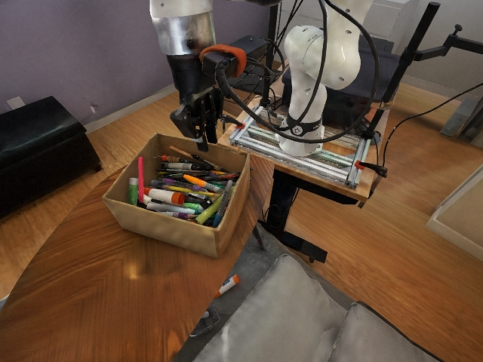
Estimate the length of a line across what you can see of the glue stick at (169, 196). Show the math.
Real size ≈ 8.1 cm
Endpoints: (148, 192), (184, 199)
Apparent size = √((184 − 148)² + (199 − 192)²) = 37 px
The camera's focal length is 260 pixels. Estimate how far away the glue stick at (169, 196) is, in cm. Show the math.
Depth = focal length × real size ÷ apparent size = 260 × 8.1 ÷ 37 = 56.9 cm
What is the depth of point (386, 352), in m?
0.586
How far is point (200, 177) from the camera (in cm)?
56.9
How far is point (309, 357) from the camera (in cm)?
66.7
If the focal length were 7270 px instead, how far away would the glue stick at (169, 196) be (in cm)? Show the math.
Depth = focal length × real size ÷ apparent size = 7270 × 8.1 ÷ 37 = 1591.5 cm
